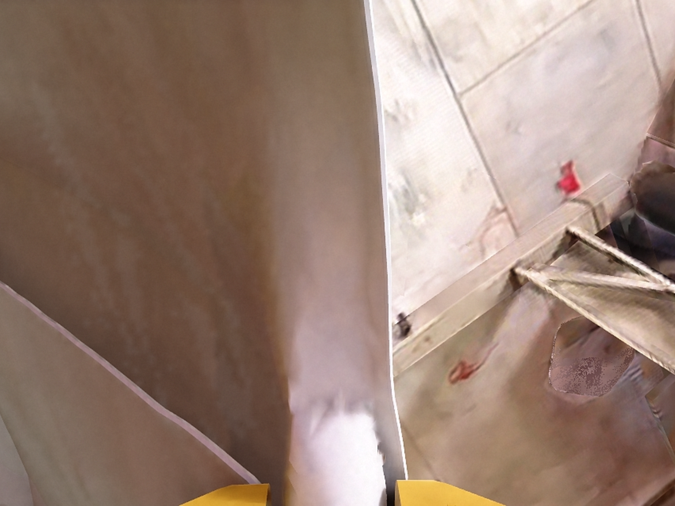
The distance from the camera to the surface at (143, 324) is 18 centimetres.
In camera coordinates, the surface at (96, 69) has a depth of 15 centimetres.
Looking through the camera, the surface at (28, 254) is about 23 centimetres away.
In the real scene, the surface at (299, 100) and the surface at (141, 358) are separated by 10 centimetres, point to point.
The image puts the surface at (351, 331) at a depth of 9 centimetres.
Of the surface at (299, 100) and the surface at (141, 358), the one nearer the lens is the surface at (299, 100).
